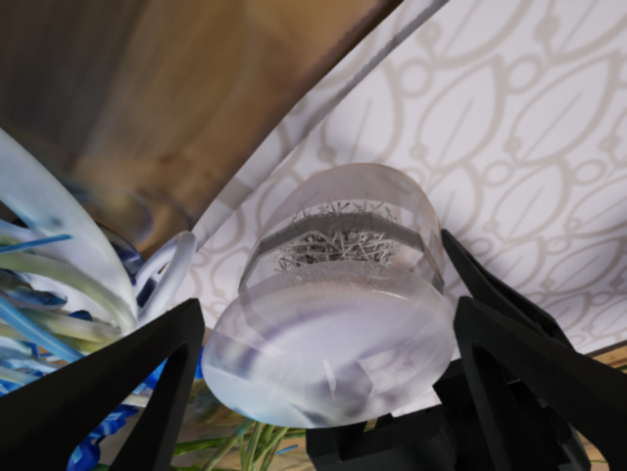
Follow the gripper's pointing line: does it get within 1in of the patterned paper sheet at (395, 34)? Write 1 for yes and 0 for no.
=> 0
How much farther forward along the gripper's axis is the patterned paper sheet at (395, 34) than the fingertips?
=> 5.7cm
